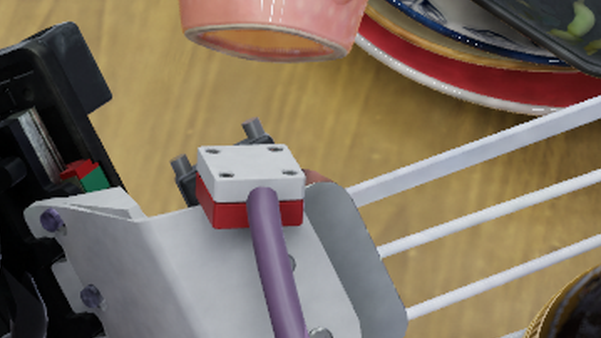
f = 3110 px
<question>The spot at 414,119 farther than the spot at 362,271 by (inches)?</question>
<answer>The gap is 18.4in.</answer>
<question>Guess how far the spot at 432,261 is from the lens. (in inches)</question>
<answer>Maybe 44.0in.</answer>
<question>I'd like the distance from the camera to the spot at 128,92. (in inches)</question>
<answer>45.7in or so.</answer>
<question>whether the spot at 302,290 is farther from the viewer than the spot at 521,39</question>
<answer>no</answer>
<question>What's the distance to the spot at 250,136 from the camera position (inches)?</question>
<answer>It's 27.1in away.</answer>
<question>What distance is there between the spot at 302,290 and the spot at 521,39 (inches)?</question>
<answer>The distance is about 18.1in.</answer>
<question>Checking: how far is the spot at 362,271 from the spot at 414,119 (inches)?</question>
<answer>Somewhere around 18.5in.</answer>
